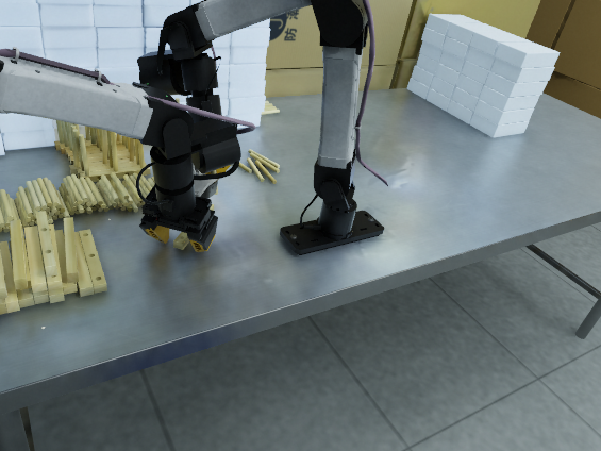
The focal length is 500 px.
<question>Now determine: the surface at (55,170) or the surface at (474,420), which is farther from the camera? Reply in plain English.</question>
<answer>It's the surface at (474,420).</answer>
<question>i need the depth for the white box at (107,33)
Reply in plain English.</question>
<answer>968 mm, roughly.</answer>
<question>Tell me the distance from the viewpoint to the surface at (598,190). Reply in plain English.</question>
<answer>Somewhere near 1292 mm.</answer>
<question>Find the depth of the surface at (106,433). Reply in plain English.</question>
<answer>Looks like 1318 mm.</answer>
